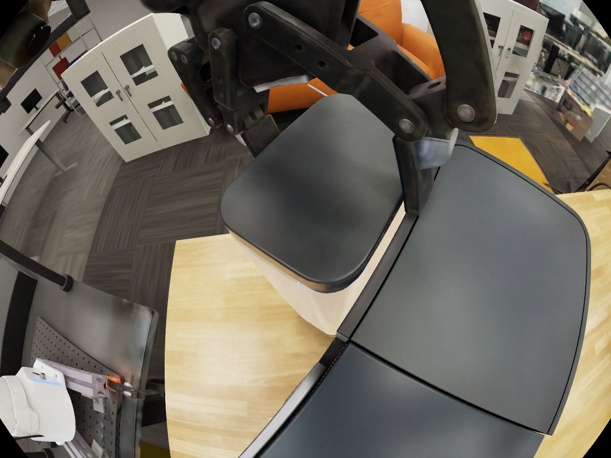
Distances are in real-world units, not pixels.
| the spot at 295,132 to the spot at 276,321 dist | 12.8 inches |
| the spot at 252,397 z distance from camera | 12.7 inches |
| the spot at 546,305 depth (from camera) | 2.7 inches |
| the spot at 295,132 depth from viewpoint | 5.3 inches |
